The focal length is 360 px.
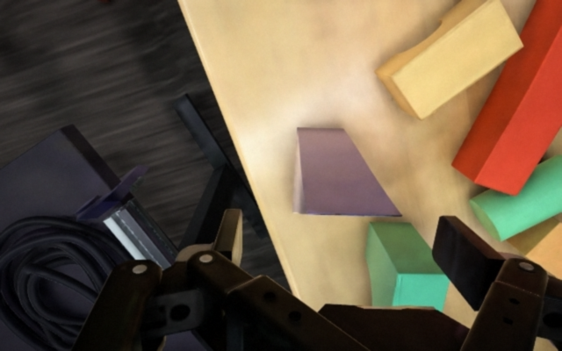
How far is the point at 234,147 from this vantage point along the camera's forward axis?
1363 millimetres

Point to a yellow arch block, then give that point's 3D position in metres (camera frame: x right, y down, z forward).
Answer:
(446, 68), at (0.106, -0.069, 0.229)

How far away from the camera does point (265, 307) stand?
83mm

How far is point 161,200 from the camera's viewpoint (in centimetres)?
144.2

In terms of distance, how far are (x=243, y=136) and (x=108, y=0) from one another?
1.147 metres

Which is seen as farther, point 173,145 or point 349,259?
point 173,145

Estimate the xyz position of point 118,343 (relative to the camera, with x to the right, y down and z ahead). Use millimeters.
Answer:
(-35, 36, 76)

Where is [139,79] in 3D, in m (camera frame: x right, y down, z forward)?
(-0.503, -0.341, 1.263)

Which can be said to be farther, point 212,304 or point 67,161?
point 67,161

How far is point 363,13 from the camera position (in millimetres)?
252

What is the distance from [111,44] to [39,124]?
41.9cm

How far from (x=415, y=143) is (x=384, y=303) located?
12.7cm

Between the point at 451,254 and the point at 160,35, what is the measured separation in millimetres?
1275

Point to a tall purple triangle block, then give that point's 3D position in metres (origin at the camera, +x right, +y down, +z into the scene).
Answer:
[327,176], at (0.023, 0.001, 0.177)

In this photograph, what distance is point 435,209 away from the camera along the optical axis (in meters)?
0.307

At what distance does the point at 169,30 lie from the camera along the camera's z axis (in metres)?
1.205

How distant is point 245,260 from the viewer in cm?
155.6

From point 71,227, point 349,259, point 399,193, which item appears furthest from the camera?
point 71,227

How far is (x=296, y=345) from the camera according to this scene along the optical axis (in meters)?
0.074
